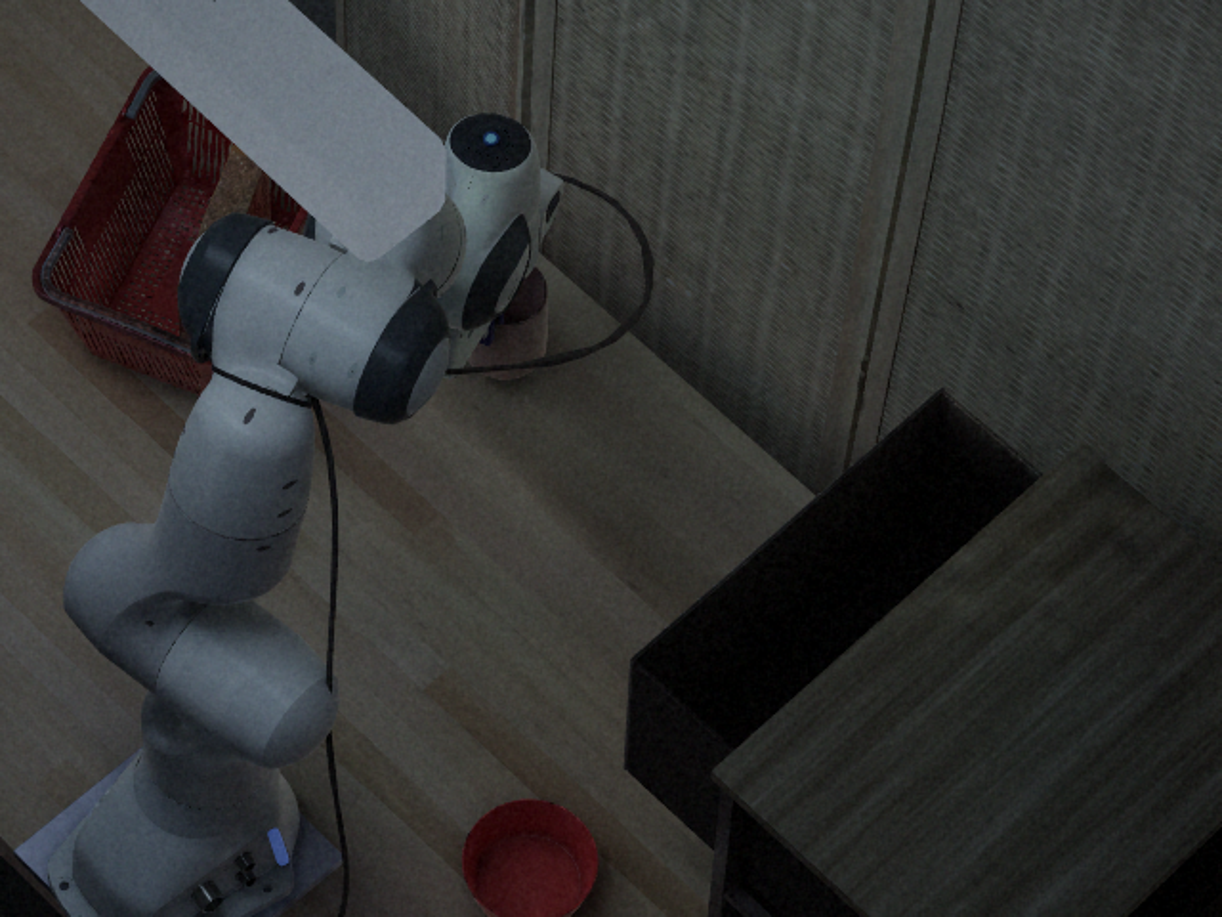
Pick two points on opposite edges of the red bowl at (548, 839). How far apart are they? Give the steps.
Physical size ≈ 11.7 cm
Opposite edges: (462, 857), (597, 857)
Size in the image = 597 − 462 = 135 px
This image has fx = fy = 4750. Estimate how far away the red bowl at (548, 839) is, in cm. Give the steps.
Distance from the camera = focal length × physical size / size in the image = 4750 × 11.7 / 135 = 411.7 cm
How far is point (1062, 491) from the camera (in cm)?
380.0
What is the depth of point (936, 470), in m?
3.975
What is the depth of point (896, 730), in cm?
369.3
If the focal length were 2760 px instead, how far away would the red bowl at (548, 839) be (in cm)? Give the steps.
Distance from the camera = focal length × physical size / size in the image = 2760 × 11.7 / 135 = 239.2 cm
